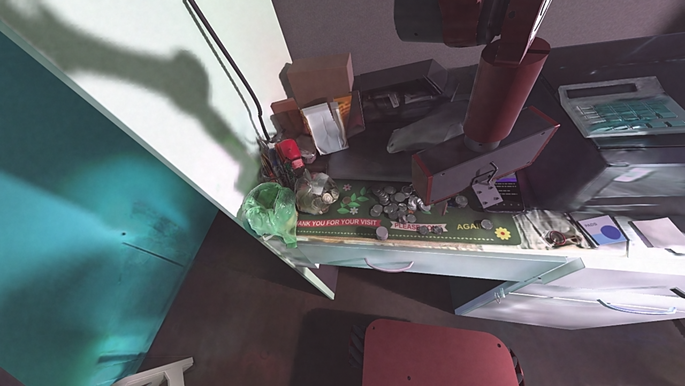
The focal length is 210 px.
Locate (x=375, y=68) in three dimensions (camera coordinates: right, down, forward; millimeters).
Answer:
(111, -414, 705)

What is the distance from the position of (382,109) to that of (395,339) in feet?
2.909

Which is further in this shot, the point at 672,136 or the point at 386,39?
the point at 386,39

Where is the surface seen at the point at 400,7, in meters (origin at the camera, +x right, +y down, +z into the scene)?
(0.048, -0.152, 0.174)

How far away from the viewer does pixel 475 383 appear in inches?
29.66

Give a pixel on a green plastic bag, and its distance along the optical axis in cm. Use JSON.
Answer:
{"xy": [279, 214], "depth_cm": 46.2}

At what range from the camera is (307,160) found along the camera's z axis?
25.93 inches

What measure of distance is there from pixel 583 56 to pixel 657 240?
0.397m

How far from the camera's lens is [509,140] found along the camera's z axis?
0.249 m

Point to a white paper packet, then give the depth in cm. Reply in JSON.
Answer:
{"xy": [326, 139], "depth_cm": 59.8}

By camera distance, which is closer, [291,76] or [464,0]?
[464,0]

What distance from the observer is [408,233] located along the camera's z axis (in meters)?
0.480

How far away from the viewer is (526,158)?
0.930 feet

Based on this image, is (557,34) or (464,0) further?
(557,34)

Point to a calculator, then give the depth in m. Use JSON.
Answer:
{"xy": [618, 98], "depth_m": 0.360}

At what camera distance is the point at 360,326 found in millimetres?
1092

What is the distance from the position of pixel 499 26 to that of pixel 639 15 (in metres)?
0.782

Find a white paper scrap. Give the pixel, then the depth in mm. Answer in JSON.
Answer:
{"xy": [666, 228], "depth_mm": 394}

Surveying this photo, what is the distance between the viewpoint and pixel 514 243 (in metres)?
0.429

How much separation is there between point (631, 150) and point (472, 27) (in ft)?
1.252

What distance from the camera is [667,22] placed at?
1.726 ft
